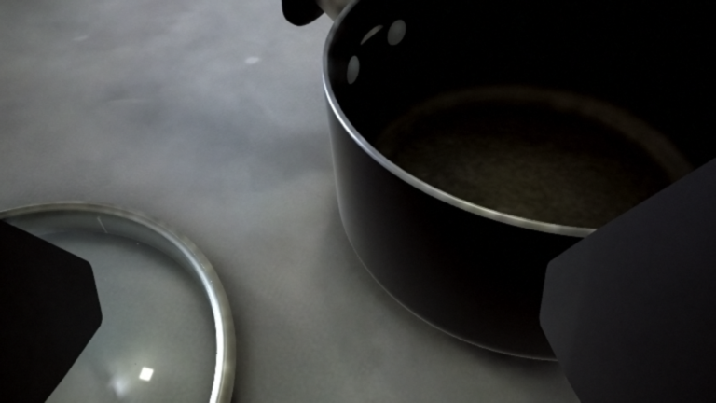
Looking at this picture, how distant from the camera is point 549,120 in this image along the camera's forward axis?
0.282 m

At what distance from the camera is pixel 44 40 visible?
364 mm

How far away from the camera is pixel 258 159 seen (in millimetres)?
278

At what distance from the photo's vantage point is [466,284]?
169mm

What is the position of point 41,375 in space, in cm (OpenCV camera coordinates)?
(-4.3, 2.4, 7.7)

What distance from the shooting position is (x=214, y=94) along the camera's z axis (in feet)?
1.037

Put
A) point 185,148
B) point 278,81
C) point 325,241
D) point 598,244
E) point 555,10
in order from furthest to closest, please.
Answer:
point 278,81 → point 185,148 → point 555,10 → point 325,241 → point 598,244

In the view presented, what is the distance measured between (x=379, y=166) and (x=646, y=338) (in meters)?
0.105

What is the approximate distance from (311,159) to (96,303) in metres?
0.189

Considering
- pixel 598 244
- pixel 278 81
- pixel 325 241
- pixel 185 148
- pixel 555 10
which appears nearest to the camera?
pixel 598 244

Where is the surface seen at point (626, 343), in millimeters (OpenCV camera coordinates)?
(31, 17, 66)

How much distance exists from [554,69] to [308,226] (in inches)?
5.85

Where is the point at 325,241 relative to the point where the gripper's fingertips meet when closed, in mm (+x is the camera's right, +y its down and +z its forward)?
(-8, 2, 149)

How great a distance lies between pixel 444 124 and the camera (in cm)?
28.3

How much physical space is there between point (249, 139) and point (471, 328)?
157 mm

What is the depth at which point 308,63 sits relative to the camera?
0.332 metres

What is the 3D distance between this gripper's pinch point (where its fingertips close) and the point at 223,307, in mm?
121

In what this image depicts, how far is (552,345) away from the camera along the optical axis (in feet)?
0.290

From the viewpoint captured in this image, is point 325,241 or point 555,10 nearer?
point 325,241

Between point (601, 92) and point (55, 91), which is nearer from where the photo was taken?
point (601, 92)

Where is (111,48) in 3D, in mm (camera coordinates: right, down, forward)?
(-155, -96, 354)

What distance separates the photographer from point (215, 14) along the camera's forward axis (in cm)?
37.6

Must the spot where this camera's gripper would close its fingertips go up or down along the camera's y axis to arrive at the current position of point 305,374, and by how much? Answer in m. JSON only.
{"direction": "down", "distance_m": 0.047}

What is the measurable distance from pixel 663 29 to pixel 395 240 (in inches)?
6.32

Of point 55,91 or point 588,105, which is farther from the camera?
point 55,91

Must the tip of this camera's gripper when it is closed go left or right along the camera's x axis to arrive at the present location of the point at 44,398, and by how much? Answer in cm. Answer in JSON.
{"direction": "left", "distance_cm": 3.7}

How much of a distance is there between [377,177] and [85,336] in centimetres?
9.5
